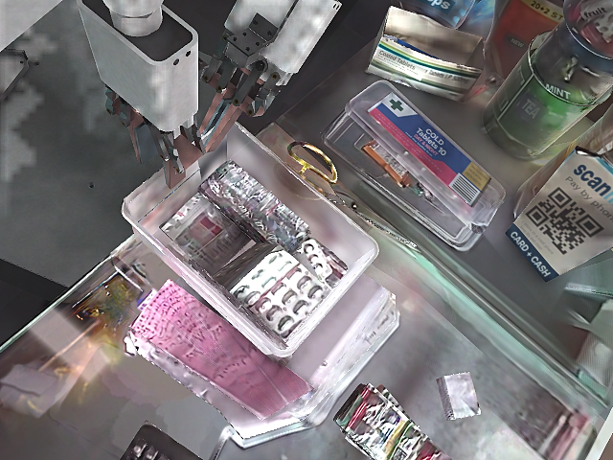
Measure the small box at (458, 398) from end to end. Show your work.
Actual size ≈ 4.6 cm
Opposite edges: (453, 374), (463, 417)
Apparent size = √((463 - 453)² + (417 - 374)²) = 44 px
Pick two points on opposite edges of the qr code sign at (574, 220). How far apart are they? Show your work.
Actual size ≈ 9.9 cm
Opposite edges: (539, 191), (609, 249)
Apparent size = √((609 - 539)² + (249 - 191)²) = 91 px
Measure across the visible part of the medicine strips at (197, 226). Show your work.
Actual size ≈ 8.5 cm
Opposite edges: (179, 209), (231, 258)
Apparent size = √((231 - 179)² + (258 - 209)²) = 71 px
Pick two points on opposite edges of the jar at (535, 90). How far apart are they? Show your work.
Actual size ≈ 10.6 cm
Opposite edges: (514, 68), (570, 127)
Apparent size = √((570 - 514)² + (127 - 68)²) = 81 px
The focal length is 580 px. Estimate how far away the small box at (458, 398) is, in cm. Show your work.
Distance from the camera = focal length × actual size / apparent size = 580 × 4.6 / 44 = 60.6 cm
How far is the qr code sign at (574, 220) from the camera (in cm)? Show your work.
Distance from the camera = focal length × actual size / apparent size = 580 × 9.9 / 91 = 63.1 cm
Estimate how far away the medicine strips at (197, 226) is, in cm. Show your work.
Distance from the camera = focal length × actual size / apparent size = 580 × 8.5 / 71 = 69.4 cm
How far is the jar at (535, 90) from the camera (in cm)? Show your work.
Distance from the camera = focal length × actual size / apparent size = 580 × 10.6 / 81 = 75.9 cm
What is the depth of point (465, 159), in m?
0.758
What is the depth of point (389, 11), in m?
0.783
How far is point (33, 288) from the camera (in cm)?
109.0
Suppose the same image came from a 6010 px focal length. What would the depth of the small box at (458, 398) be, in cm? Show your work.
Distance from the camera = focal length × actual size / apparent size = 6010 × 4.6 / 44 = 628.3 cm
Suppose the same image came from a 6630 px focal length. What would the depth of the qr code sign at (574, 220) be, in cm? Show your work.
Distance from the camera = focal length × actual size / apparent size = 6630 × 9.9 / 91 = 721.3 cm
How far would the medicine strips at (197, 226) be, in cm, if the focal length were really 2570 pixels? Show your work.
Distance from the camera = focal length × actual size / apparent size = 2570 × 8.5 / 71 = 307.7 cm
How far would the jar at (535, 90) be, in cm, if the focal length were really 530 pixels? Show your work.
Distance from the camera = focal length × actual size / apparent size = 530 × 10.6 / 81 = 69.4 cm
